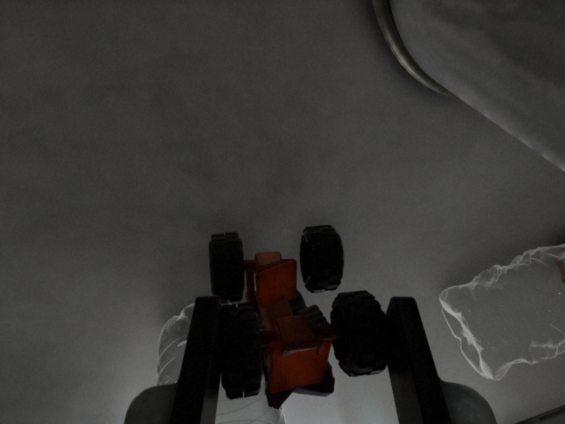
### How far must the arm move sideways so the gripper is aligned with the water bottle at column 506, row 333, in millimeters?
121 millimeters right

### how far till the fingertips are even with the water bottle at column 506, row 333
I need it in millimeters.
39 millimeters

